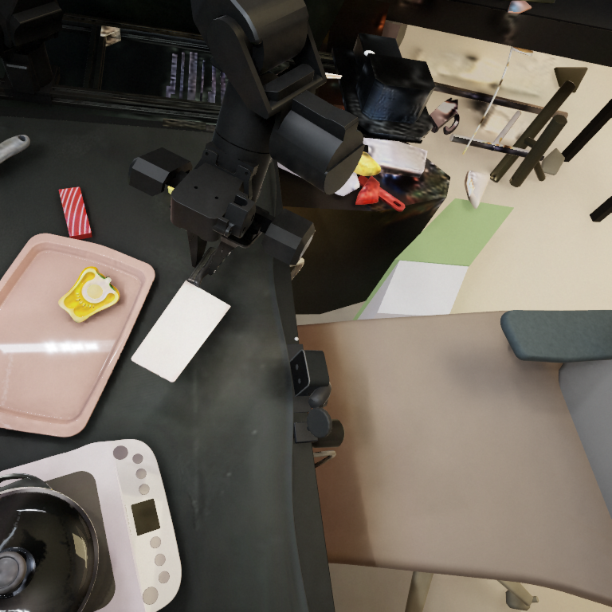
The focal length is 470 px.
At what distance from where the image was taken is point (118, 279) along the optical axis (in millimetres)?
561

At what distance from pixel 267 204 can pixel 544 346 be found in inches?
19.81

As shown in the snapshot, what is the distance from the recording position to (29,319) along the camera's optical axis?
514mm

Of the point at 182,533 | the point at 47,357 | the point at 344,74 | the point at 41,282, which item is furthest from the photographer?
the point at 344,74

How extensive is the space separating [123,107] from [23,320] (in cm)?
36.2

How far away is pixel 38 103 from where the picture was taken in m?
0.667

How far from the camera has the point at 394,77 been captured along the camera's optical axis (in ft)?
2.419

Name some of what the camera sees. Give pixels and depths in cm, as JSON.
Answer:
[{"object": "red toy", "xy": [363, 198], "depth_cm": 104.1}, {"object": "cooking pot", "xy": [40, 484], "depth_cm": 37.3}, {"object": "white toy knife", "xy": [187, 323], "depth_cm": 48.8}]

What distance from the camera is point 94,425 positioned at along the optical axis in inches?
18.90

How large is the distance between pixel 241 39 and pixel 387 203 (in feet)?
2.570

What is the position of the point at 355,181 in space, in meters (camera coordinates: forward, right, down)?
(1.063, 0.112, -0.284)

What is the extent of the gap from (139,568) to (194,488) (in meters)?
0.087

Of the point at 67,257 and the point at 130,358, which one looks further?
the point at 67,257

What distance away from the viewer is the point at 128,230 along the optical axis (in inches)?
23.60

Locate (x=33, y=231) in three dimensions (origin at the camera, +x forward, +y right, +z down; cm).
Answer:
(56.8, -33.1, -9.1)

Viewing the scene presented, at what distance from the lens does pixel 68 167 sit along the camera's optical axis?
0.624 metres

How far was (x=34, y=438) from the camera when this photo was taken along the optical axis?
462 millimetres

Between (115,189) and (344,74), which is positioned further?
(344,74)
